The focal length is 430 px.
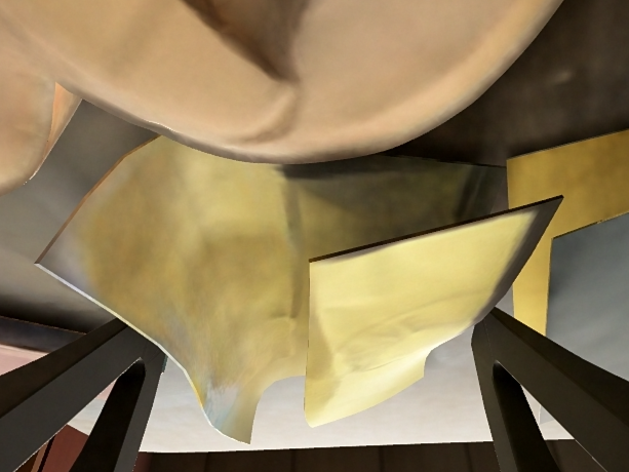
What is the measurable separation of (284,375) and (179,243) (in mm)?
91

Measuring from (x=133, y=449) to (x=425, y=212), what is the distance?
8.3 cm

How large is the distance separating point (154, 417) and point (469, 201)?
201 mm

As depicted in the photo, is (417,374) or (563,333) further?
(417,374)

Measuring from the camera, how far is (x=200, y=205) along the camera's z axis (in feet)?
0.284

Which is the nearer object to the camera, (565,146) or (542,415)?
(565,146)

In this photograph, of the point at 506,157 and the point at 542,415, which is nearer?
the point at 506,157

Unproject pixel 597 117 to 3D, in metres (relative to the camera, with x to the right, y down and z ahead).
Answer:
(0.052, -0.022, 0.076)

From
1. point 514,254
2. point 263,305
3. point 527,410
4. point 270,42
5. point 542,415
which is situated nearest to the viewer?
point 270,42

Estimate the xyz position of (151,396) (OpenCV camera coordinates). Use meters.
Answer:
(-0.039, 0.039, 0.106)

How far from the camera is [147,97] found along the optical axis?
0.047 meters

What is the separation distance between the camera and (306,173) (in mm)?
79

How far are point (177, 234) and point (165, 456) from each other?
5.272ft

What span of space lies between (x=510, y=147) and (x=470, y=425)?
0.193m

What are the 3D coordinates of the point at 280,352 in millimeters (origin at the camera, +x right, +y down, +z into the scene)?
(-11, 39, 146)

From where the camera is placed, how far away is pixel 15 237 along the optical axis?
10.8 cm

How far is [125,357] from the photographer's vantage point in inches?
3.65

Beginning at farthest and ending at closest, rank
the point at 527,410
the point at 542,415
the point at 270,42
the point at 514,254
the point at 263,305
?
the point at 542,415 → the point at 263,305 → the point at 527,410 → the point at 514,254 → the point at 270,42

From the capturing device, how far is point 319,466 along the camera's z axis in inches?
54.65

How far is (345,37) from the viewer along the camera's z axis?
4.1 cm

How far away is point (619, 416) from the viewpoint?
59 mm

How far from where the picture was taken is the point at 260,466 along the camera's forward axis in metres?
1.402

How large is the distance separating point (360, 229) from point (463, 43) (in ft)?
0.182
